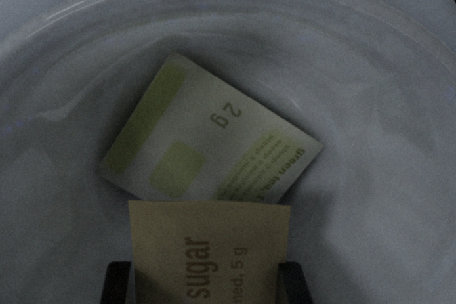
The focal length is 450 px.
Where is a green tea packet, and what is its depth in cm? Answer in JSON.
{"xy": [201, 121], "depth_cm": 15.2}
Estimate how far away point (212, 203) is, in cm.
12.3
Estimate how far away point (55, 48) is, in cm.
9.1
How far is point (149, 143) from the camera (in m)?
0.16
